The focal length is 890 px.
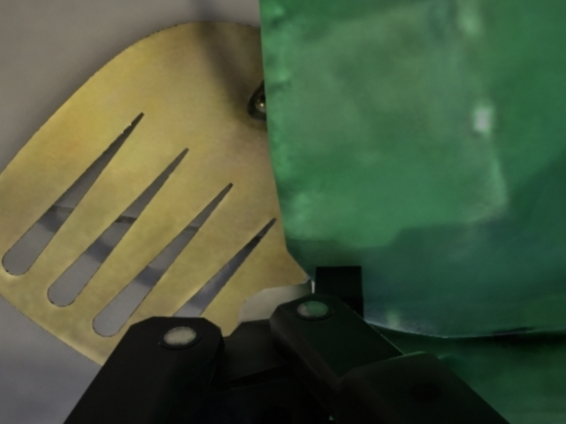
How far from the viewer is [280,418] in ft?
0.40

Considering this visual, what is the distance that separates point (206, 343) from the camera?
0.387 feet

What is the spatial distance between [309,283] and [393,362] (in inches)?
1.60

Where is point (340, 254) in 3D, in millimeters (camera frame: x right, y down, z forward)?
(9, 7, 139)

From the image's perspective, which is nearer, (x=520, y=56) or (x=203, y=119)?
(x=520, y=56)

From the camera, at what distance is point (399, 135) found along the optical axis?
120 mm

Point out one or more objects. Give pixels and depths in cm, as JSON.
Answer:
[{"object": "spatula", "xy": [190, 102], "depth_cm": 20.3}]

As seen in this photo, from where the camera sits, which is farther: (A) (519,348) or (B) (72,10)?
(B) (72,10)

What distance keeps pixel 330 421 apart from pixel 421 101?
5.3 cm

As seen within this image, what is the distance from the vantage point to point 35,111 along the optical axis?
21.8 centimetres

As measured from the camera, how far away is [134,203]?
23.3 centimetres

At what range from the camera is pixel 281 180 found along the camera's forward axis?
0.421 ft

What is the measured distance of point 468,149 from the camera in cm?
12.1

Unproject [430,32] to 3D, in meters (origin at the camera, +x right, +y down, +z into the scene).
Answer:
(0.018, -0.022, 0.111)

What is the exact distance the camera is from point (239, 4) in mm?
199

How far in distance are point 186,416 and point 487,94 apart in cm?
5.7

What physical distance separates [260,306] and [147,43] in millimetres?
86
